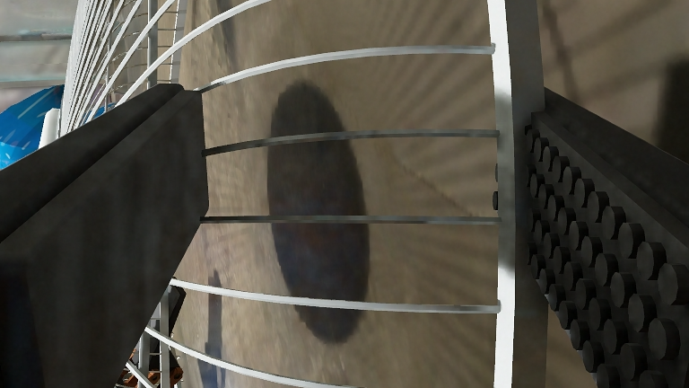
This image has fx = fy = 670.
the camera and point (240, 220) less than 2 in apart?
nope
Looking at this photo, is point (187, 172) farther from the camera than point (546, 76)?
nope
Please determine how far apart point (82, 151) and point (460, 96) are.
4.9 in
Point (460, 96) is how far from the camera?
7.0 in
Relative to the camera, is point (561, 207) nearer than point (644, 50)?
yep
